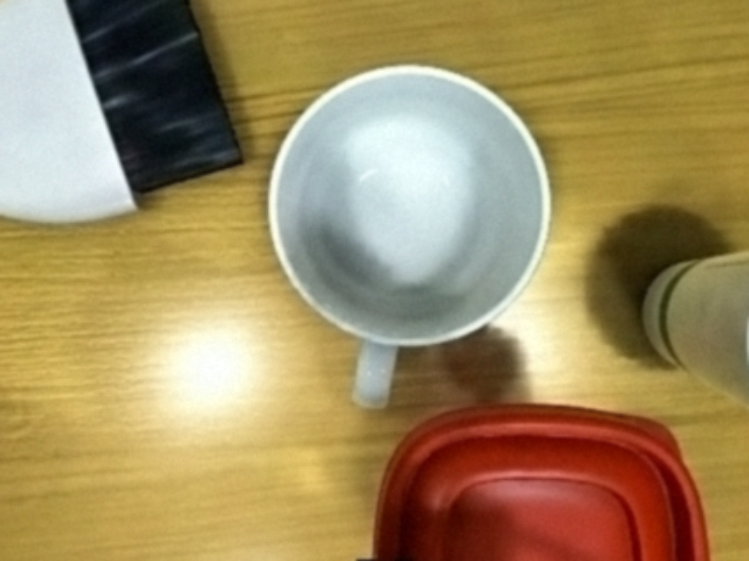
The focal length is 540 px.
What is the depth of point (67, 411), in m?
0.31
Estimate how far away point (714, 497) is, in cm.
30.2
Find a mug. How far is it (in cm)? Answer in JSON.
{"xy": [437, 155], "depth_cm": 30.5}
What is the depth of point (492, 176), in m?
0.29
